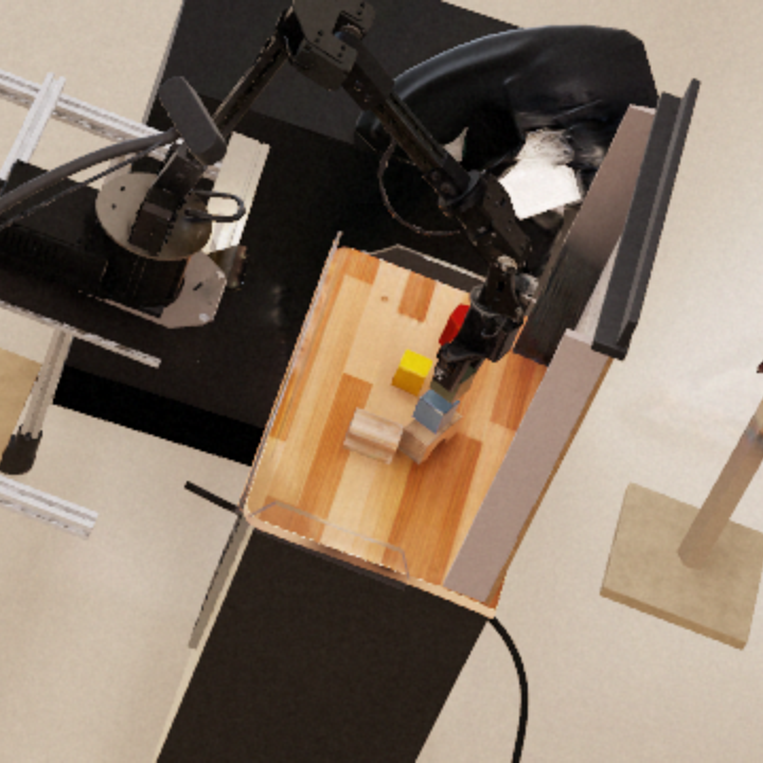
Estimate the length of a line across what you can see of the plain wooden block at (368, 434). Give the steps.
True size ~ 5.2 cm
Edges: (347, 426), (398, 445)
Apparent size = sqrt((398 - 347)**2 + (445 - 426)**2) = 54 px
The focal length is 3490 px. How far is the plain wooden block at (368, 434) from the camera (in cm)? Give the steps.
Depth = focal length * true size / apparent size = 3490 * 5.2 / 54 = 336.1 cm
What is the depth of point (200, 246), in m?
3.29
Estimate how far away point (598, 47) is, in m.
3.86
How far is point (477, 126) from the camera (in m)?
3.71
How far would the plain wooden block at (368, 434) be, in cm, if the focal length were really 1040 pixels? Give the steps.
Depth = focal length * true size / apparent size = 1040 * 5.2 / 54 = 100.1 cm
